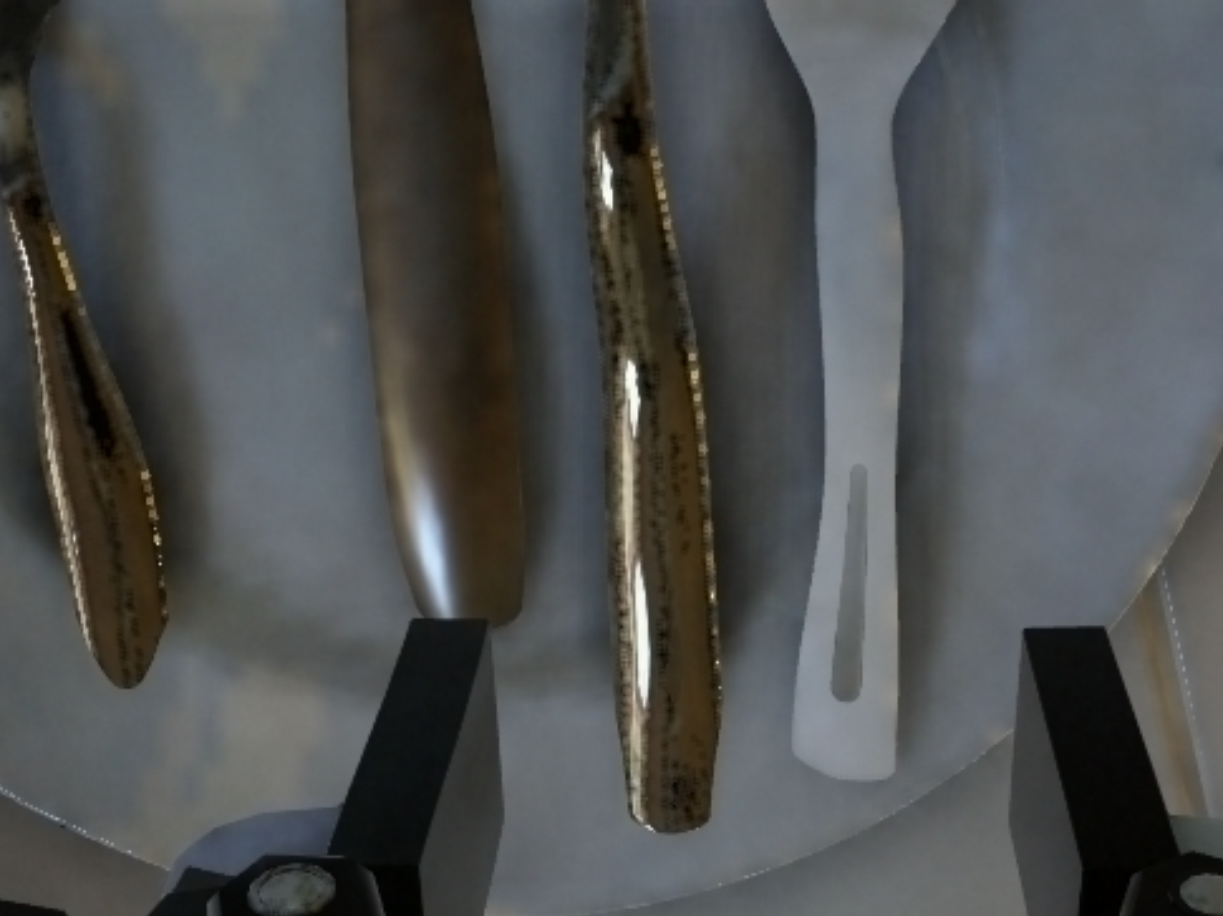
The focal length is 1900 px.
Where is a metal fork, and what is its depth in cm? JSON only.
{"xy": [674, 475], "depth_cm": 24.6}
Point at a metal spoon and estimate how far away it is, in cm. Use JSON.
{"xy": [117, 569], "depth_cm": 25.9}
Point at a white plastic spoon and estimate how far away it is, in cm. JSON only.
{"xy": [840, 657], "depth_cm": 25.5}
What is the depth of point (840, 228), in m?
0.226
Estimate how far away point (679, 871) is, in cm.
27.2
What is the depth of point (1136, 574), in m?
0.247
